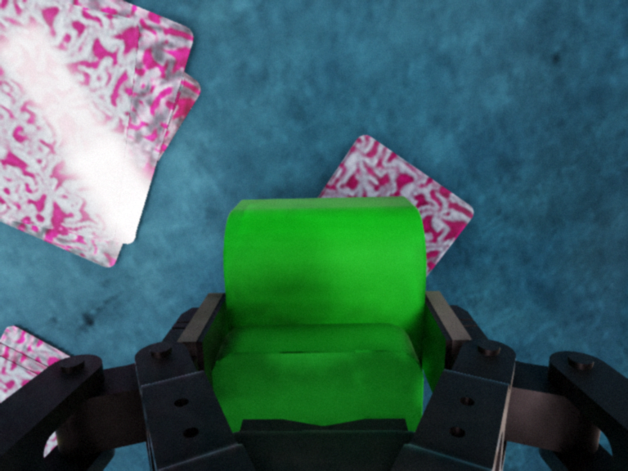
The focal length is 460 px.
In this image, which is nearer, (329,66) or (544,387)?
(544,387)

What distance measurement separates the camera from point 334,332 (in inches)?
5.30

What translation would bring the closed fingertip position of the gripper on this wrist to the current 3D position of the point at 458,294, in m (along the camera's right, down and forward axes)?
(0.059, -0.003, 0.044)

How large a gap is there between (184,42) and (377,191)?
0.304ft

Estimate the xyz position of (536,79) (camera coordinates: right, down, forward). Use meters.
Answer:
(0.085, -0.060, 0.174)

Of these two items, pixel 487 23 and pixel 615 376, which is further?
pixel 487 23

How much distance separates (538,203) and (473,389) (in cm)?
12.7

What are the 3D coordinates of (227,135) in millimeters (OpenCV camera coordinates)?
(-34, -40, 181)

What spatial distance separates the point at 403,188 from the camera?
0.183m

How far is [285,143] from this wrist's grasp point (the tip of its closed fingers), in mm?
73

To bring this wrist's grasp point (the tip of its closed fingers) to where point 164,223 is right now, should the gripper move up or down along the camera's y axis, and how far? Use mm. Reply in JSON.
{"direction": "up", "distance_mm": 33}

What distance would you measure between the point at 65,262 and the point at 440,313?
6.18 inches

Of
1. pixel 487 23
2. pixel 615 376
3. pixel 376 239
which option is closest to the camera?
pixel 615 376

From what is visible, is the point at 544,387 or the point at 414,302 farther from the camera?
the point at 414,302

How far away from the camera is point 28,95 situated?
6.91 inches

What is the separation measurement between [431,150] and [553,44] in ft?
0.191

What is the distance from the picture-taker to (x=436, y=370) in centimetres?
12.5

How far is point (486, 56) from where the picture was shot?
0.566 ft

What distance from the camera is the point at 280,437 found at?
81mm

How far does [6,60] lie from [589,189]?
23.3 centimetres

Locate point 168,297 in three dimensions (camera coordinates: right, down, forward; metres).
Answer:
(-0.064, 0.027, 0.199)

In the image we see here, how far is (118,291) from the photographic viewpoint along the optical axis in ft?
0.651

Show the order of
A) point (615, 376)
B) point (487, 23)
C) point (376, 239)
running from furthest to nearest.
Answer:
point (487, 23), point (376, 239), point (615, 376)

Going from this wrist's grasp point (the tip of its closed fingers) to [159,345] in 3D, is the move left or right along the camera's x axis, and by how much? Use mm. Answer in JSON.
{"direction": "left", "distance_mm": 40}

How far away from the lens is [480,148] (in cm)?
18.1

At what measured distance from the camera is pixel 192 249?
193mm

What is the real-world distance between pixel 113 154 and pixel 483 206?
0.494ft
